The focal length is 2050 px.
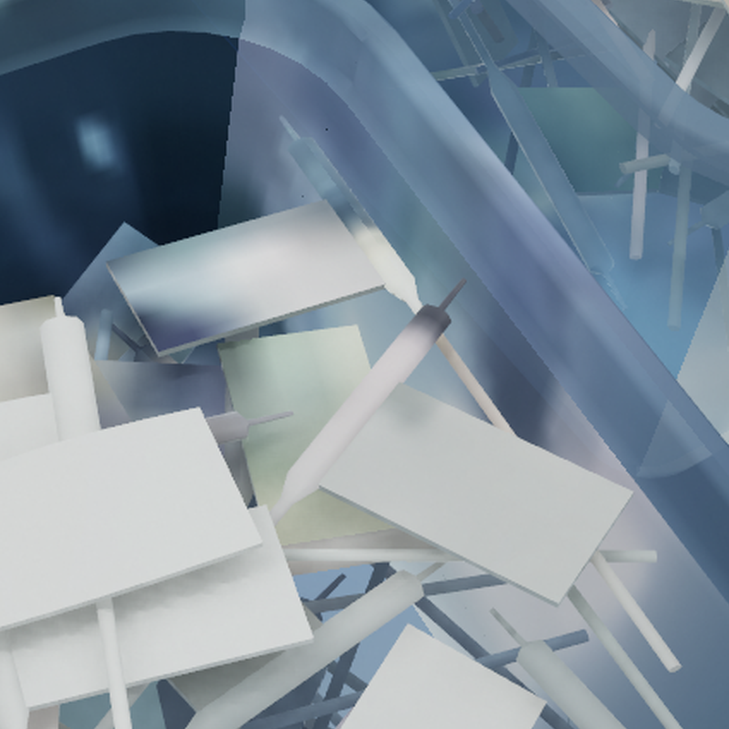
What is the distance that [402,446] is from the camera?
0.19m

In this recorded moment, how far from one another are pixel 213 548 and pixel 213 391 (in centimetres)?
3.4

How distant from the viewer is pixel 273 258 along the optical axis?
8.43 inches

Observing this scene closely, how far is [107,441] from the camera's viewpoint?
18.2 cm

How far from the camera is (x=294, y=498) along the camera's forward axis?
18.8cm

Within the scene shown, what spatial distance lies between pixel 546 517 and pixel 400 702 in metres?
0.02

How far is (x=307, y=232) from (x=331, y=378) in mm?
19

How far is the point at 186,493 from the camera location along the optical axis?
0.588 feet

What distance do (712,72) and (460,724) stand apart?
82 millimetres

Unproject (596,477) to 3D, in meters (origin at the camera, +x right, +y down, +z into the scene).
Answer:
(0.021, 0.010, 0.190)

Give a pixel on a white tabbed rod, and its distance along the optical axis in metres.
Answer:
[568, 510], 0.187 metres

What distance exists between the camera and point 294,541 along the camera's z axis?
0.19m

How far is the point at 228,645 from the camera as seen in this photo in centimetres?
17.5

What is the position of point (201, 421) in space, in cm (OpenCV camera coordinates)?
(-1.5, 0.5, 18.4)

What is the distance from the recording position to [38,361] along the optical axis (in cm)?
20.4
